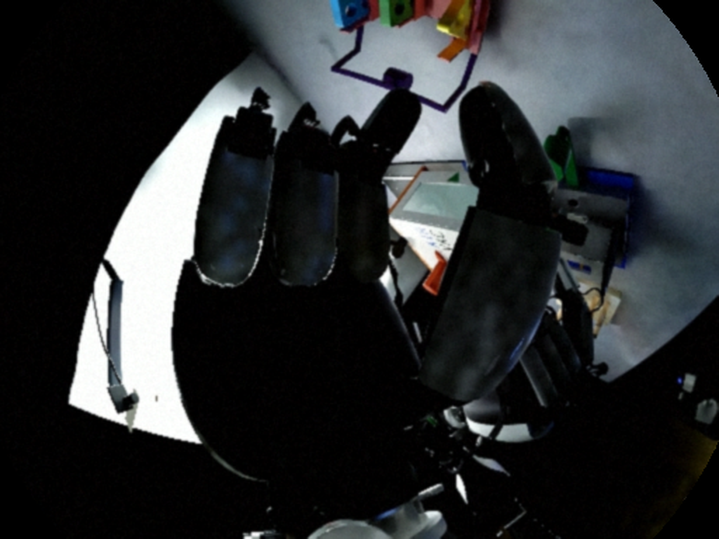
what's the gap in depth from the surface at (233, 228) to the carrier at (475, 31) 76 millimeters.
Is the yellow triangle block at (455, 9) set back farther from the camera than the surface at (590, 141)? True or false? False.
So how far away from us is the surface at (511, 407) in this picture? 152 millimeters.
